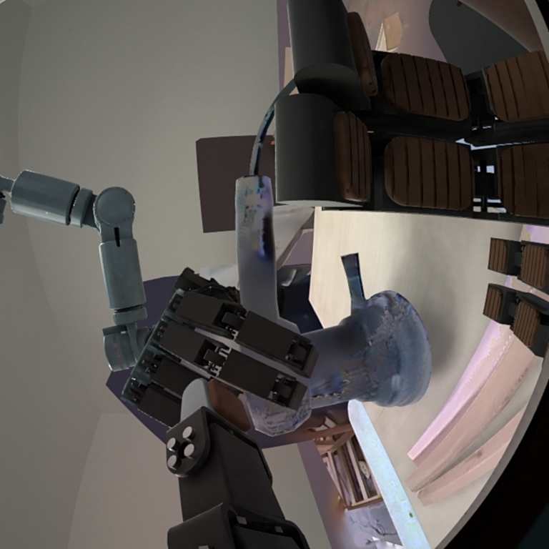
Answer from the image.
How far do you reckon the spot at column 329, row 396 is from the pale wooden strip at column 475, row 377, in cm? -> ~12 centimeters.
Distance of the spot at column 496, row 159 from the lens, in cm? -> ~5 centimeters.
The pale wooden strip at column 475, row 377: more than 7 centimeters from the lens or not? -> Yes.
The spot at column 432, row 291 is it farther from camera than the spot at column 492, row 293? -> Yes.
